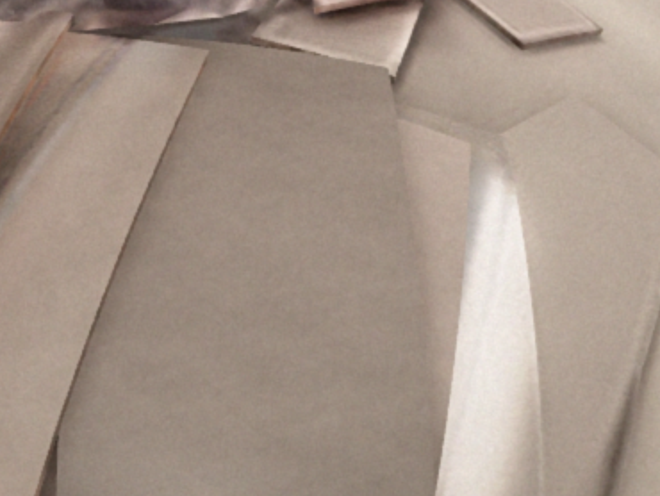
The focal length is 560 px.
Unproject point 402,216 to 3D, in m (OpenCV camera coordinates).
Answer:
(0.020, -0.009, 0.155)

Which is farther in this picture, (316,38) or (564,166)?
(316,38)

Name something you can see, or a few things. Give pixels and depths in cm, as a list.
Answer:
- beige panel [302, 445]: 11.6 cm

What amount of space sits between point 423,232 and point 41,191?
11.1cm

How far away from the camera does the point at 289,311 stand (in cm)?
13.5

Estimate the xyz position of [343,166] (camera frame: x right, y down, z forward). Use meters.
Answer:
(0.004, -0.024, 0.164)

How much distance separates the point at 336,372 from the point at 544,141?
122 mm

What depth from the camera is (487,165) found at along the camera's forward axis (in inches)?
7.11

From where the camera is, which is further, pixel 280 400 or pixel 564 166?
pixel 564 166

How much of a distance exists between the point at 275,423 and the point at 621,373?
9.8cm

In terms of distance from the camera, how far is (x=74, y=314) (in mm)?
127

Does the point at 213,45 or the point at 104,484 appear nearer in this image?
the point at 104,484

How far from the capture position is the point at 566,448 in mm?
128

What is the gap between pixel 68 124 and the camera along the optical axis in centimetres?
16.6

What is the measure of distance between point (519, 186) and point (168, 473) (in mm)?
137

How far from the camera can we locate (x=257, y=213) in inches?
5.97

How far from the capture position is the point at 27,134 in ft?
0.534

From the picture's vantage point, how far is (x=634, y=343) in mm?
148
